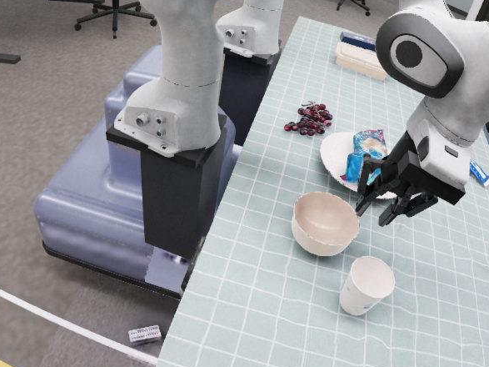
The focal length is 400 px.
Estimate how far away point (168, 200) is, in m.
0.882
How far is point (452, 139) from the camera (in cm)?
42.5
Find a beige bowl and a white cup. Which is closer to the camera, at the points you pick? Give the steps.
Beige bowl: at (331, 218), depth ≈ 69.8 cm
White cup: at (376, 279), depth ≈ 59.5 cm
Comparison: 59.5 < 69.8
Closer to the camera: white cup
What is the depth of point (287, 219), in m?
0.708
